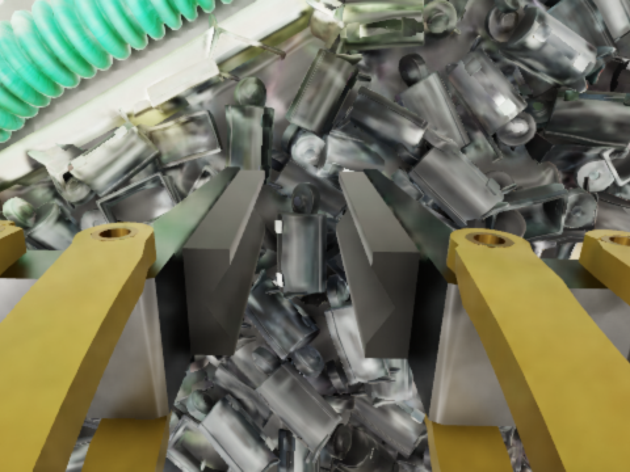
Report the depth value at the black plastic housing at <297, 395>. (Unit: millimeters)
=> The black plastic housing at <297, 395> sits about 139 mm away.
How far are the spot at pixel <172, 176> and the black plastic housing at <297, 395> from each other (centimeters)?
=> That's roughly 9 cm.
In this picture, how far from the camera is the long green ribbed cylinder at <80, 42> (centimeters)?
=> It's about 14 cm away.
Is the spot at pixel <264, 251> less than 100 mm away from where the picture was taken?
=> nope
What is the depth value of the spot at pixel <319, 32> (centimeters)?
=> The spot at pixel <319, 32> sits about 15 cm away.
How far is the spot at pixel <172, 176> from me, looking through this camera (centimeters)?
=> Roughly 17 cm.
